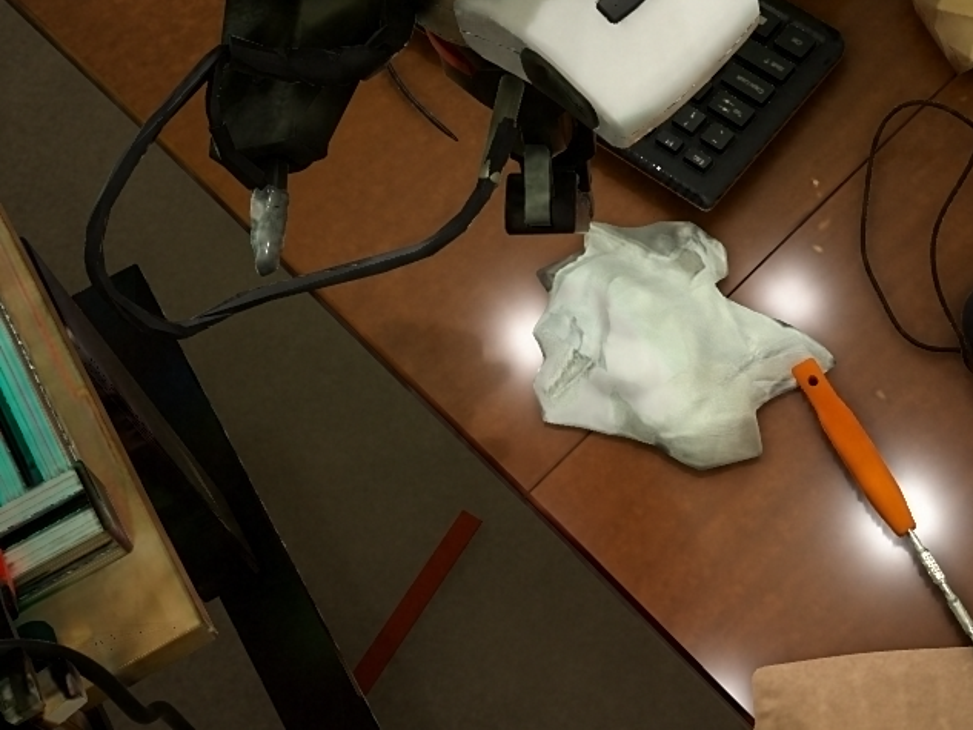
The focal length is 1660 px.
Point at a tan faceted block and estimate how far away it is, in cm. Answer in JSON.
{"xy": [972, 48], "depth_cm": 90.6}
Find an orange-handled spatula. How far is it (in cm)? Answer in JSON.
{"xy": [890, 504], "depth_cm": 82.2}
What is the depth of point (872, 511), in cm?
83.4
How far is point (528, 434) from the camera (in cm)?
86.0
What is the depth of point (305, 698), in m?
1.43
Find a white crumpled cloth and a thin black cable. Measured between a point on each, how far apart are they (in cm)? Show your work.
White crumpled cloth: at (641, 351), depth ~ 86.6 cm
Thin black cable: at (863, 229), depth ~ 89.1 cm
Gap in the image plane ~ 13.7 cm
Depth gap = 89.1 - 86.6 = 2.5 cm
Distance = sqrt(gap in the image plane**2 + depth gap**2) = sqrt(13.7**2 + 2.5**2) = 13.9 cm
